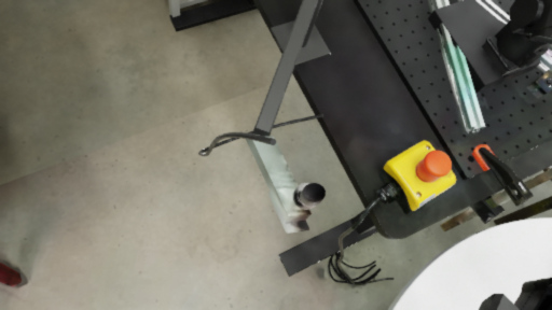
Q: Is the surface at (152, 5) nearer to the camera than the yellow emergency stop box located at (397, 185), or the other way round?
A: The yellow emergency stop box located at (397, 185)
Q: What distance is there between the yellow emergency stop box located at (397, 185) and the surface at (283, 292)?
A: Approximately 87.6 centimeters
Q: From the camera, how far is the surface at (459, 206)?
A: Approximately 69.4 centimeters
Q: How much farther than the surface at (408, 286) is the surface at (214, 112) from the camera?
A: Approximately 82.3 centimeters
Q: Distance between the surface at (428, 31) and the surface at (152, 5) please
A: Approximately 123.8 centimeters
